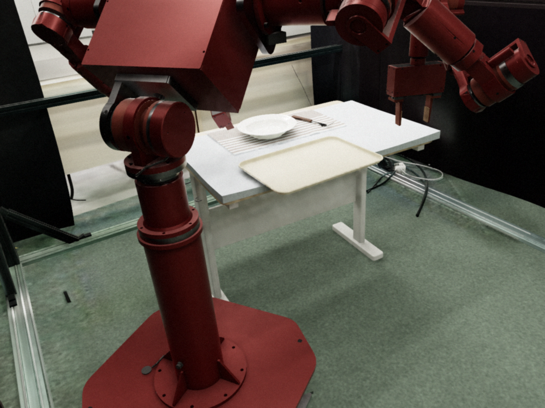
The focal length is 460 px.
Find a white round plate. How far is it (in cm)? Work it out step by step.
Location: (279, 126)
Opposite edges: (237, 128), (295, 125)
Apparent span = √((295 - 237)² + (128 - 125)²) = 58 px
True span ≈ 20.7 cm
Depth = focal length × true span / apparent span = 460 × 20.7 / 58 = 164.2 cm
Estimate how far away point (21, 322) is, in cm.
180.6
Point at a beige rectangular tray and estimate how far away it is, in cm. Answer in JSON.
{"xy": [296, 174], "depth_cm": 133.6}
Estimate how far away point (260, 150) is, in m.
1.530
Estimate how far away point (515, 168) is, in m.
2.370
